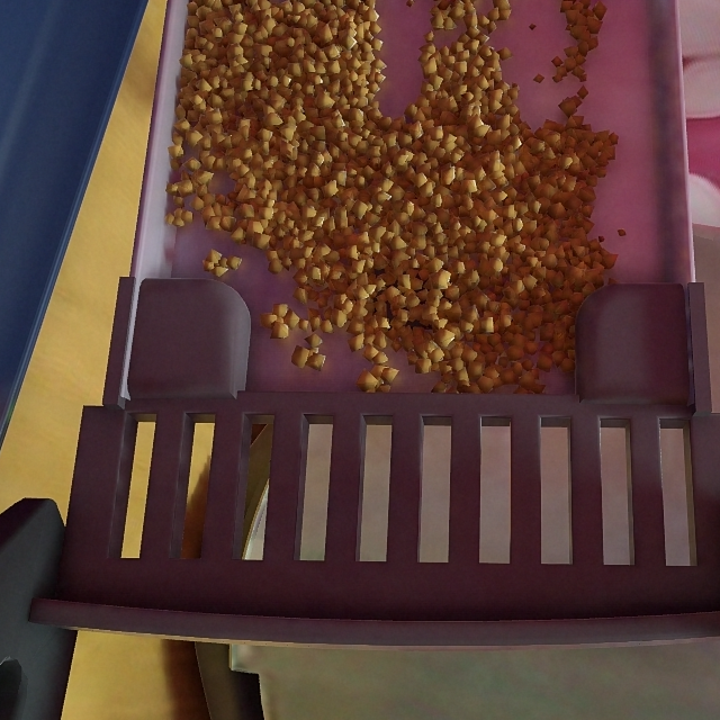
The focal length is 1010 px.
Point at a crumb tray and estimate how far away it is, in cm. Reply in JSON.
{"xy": [172, 318], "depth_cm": 10.6}
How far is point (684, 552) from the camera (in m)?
0.227
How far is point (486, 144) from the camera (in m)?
0.115
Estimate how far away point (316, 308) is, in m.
0.110
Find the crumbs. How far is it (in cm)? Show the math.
Location: (528, 279)
Edges: (173, 196), (595, 196)
Apparent size = 595 - 173 = 422 px
True size ≈ 4.8 cm
Distance from the camera = focal length · true size / apparent size = 1010 · 4.8 / 422 = 11.5 cm
